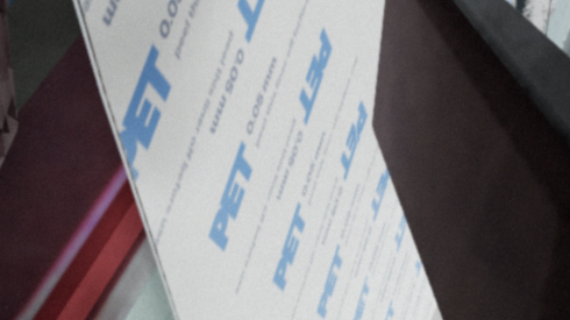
how much left or right till im lined up with the spot at pixel 370,239 About 1.4 inches right.
How far is it, along the gripper's heading, from the fingertips to the spot at pixel 243,294? It's 0.3 inches.
How far above or below the gripper's pointing line is the spot at pixel 243,294 in the wrist camera image? 1.5 inches down in the tool frame.
what is distance of the spot at pixel 370,239 to the camera 7.2 inches from the camera.
In the eye-in-hand camera, how far vertically is the spot at pixel 370,239 from the gripper's approach line? Move 2.5 inches down.
